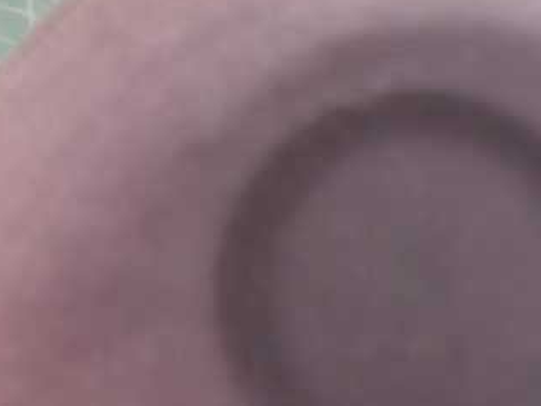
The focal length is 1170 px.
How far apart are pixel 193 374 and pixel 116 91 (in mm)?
56

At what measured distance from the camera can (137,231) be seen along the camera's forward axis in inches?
4.94

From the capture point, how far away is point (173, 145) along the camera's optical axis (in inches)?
4.79

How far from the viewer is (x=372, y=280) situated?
0.159 meters

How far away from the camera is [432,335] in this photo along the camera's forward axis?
0.520ft

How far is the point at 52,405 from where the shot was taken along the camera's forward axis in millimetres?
108

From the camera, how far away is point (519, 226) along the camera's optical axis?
0.157 metres

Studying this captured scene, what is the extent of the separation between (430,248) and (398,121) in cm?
1.8

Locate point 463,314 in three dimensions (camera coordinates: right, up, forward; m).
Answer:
(0.026, -0.015, 0.158)

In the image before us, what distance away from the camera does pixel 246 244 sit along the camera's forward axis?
0.526 ft

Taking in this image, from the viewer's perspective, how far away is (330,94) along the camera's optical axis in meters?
0.147

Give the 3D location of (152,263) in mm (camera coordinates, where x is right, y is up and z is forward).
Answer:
(-13, -7, 133)

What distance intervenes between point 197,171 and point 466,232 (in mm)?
42

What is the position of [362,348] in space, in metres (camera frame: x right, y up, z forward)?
(0.013, -0.020, 0.160)

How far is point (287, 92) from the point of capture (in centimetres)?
13.6
